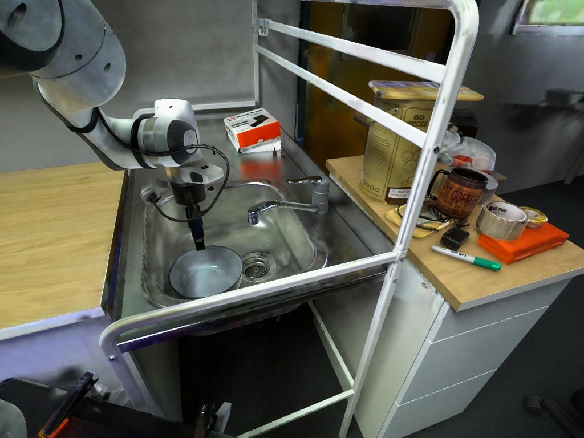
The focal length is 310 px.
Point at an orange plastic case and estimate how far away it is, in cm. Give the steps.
Position in the image: (500, 250)
Opposite edges: (486, 250), (569, 236)
Apparent size = √((569 - 486)² + (250 - 236)²) = 84 px
Actual size ≈ 20.1 cm
Depth = focal length × actual size / apparent size = 310 × 20.1 / 84 = 74.2 cm
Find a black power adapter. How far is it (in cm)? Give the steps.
Position in the image: (453, 237)
Opposite edges: (444, 233), (464, 243)
Apparent size = √((464 - 444)² + (243 - 233)²) = 22 px
Actual size ≈ 5.4 cm
Depth = focal length × actual size / apparent size = 310 × 5.4 / 22 = 76.1 cm
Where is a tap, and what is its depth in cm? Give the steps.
Position in the image: (321, 191)
Opposite edges: (318, 214), (322, 174)
Apparent size = √((322 - 318)² + (214 - 174)²) = 40 px
Actual size ≈ 10.8 cm
Depth = focal length × actual size / apparent size = 310 × 10.8 / 40 = 83.7 cm
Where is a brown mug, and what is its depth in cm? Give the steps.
Position in the image: (454, 197)
Opposite edges: (443, 214), (466, 168)
Apparent size = √((466 - 443)² + (214 - 168)²) = 51 px
Actual size ≈ 13.3 cm
Depth = focal length × actual size / apparent size = 310 × 13.3 / 51 = 80.8 cm
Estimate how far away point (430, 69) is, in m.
0.453
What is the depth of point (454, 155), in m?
1.156
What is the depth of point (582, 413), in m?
0.903
